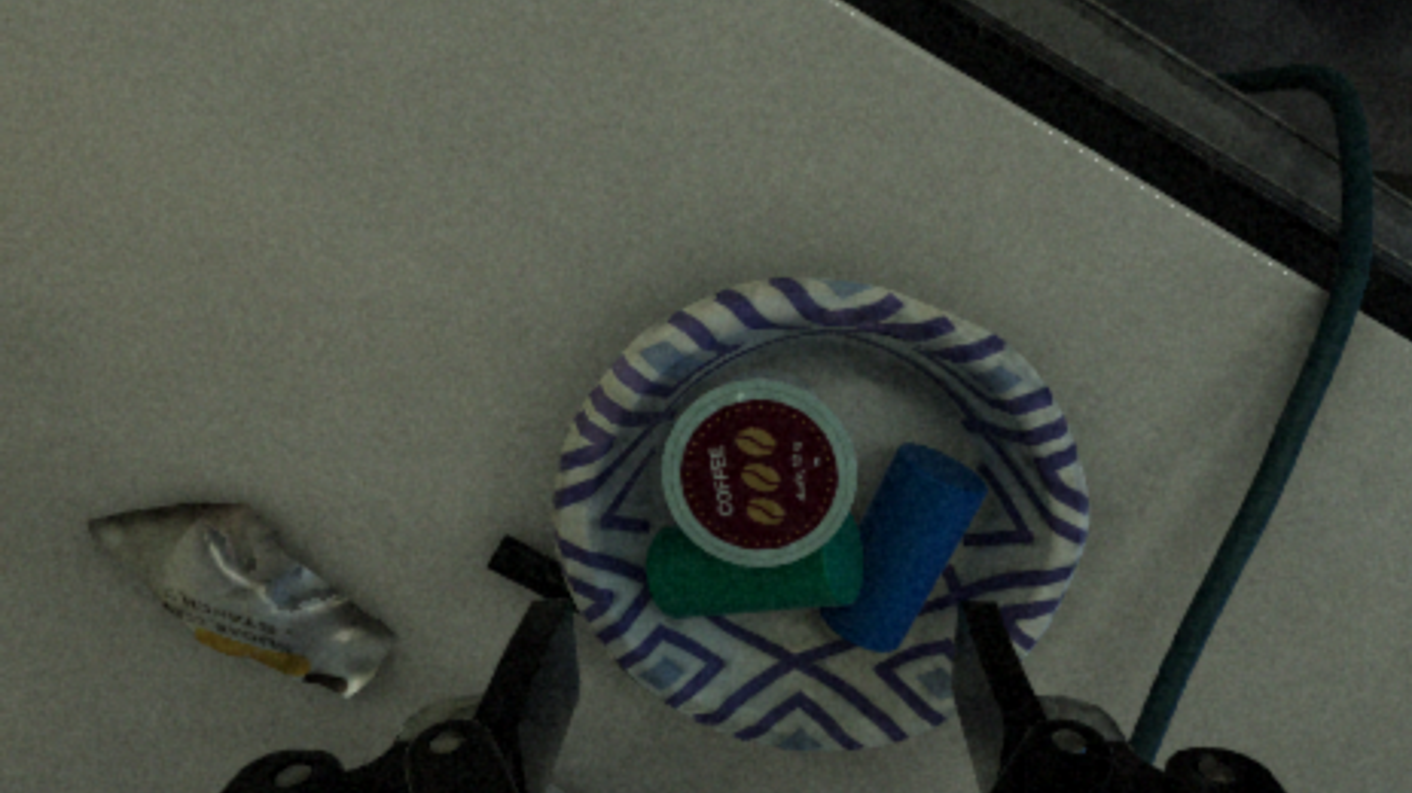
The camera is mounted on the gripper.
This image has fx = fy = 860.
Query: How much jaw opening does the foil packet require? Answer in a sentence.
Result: The foil packet measures 4cm across.
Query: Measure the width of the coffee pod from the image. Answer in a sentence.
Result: To fit around the coffee pod, the fingers should spread 5cm.
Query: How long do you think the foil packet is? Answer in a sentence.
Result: Along its longest axis, the foil packet measures 9cm.
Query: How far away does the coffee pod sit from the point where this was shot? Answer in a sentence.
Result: The coffee pod lies at roughly 22cm from the camera.
